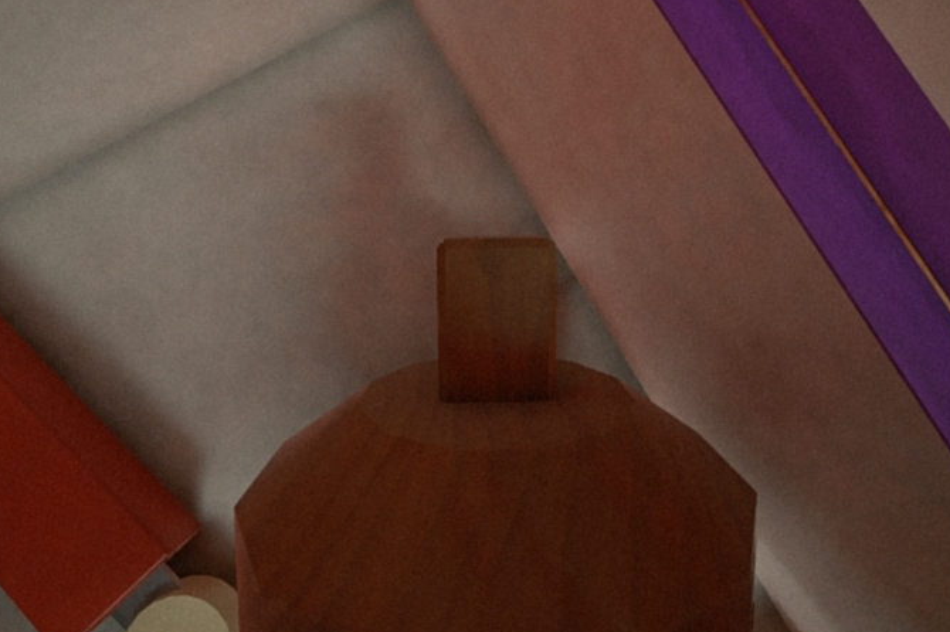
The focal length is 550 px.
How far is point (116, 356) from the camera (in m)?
0.12
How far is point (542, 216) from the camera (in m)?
0.12
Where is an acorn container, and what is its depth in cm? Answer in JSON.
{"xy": [390, 560], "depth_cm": 5.2}
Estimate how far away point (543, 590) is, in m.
0.05
